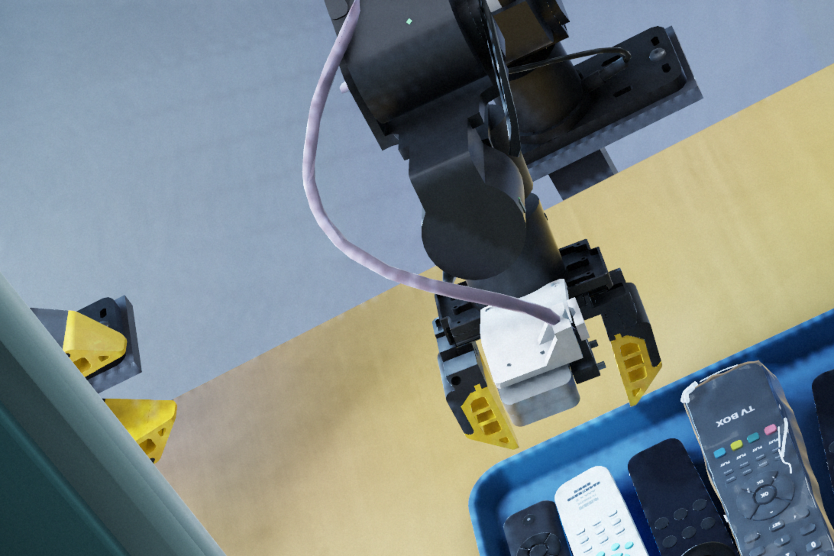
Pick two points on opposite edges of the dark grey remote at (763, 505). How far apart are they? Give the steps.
True span ≈ 5.8 cm
Endpoints: (725, 519), (818, 486)
Span in the image = √((818 - 725)² + (519 - 486)²) = 99 px
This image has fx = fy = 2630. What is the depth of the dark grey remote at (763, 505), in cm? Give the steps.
Depth = focal length · true span / span in the image = 2630 · 5.8 / 99 = 154.1 cm
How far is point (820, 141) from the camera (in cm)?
178.3
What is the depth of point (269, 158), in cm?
338.6
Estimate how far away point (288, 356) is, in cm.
187.9
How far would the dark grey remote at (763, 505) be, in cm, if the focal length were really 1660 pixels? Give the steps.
Depth = focal length · true span / span in the image = 1660 · 5.8 / 99 = 97.3 cm
